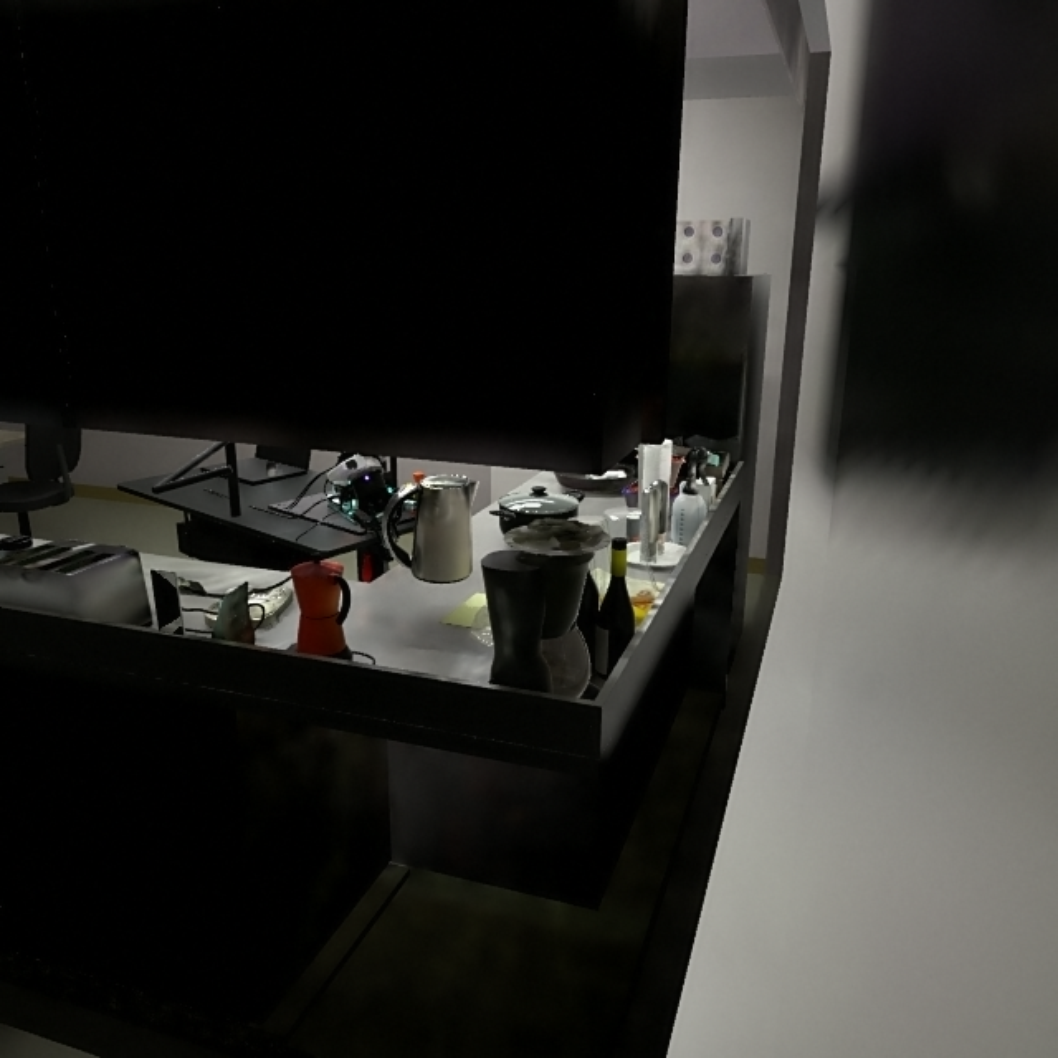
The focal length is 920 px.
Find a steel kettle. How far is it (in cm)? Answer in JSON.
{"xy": [440, 511], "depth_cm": 208.8}
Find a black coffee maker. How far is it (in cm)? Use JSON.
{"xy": [533, 582], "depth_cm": 156.3}
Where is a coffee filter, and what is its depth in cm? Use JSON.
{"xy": [544, 531], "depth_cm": 162.6}
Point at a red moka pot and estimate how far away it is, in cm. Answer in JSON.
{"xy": [328, 584], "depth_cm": 180.4}
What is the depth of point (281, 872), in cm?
203.8
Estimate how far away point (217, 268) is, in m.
1.56
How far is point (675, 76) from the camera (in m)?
1.52
